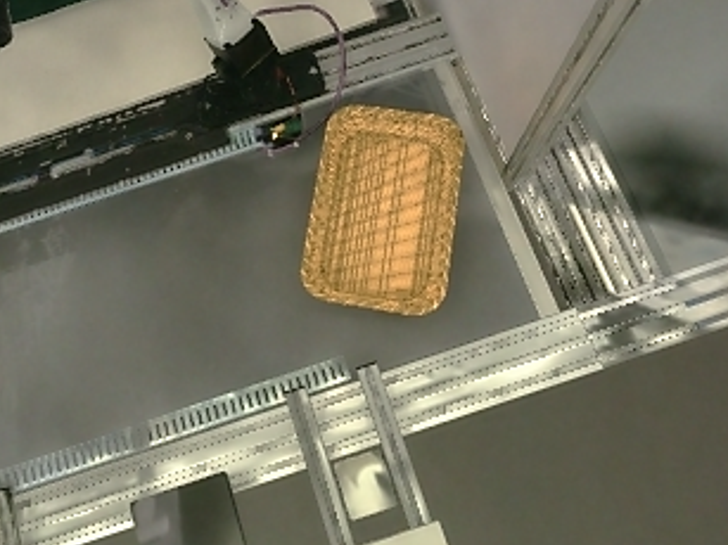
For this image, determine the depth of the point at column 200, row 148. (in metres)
Approximately 1.103 metres

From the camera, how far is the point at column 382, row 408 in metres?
Approximately 1.002 metres

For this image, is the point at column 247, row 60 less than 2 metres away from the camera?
Yep

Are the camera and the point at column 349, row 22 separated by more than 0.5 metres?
Yep

